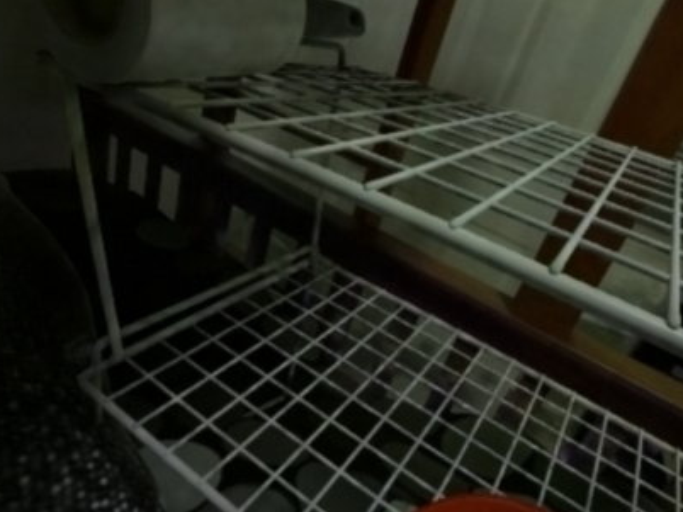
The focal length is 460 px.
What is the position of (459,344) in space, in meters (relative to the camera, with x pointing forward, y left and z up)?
(0.634, -0.167, -0.126)

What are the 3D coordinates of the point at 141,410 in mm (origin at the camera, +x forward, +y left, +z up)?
(489, 211, -166)

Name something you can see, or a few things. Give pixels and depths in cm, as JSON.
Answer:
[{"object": "white wire shelf rack", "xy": [230, 511], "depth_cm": 23.4}]

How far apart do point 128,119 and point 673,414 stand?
974 millimetres

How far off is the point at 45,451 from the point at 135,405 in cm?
21.6

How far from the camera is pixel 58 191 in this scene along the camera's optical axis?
892 mm

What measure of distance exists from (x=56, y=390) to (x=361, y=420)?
371 mm

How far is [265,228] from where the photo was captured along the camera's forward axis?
0.796 meters

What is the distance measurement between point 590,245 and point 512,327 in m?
0.486

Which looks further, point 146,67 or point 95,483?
point 95,483

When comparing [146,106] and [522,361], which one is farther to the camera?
[522,361]

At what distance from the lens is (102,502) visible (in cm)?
28.4

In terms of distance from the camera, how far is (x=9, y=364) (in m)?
0.310

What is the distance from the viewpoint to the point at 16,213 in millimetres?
496

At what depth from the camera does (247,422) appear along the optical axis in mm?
510

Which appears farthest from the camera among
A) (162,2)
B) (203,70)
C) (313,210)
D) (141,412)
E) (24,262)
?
(313,210)

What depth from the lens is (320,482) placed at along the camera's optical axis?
17.66 inches

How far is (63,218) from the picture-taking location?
0.809 m
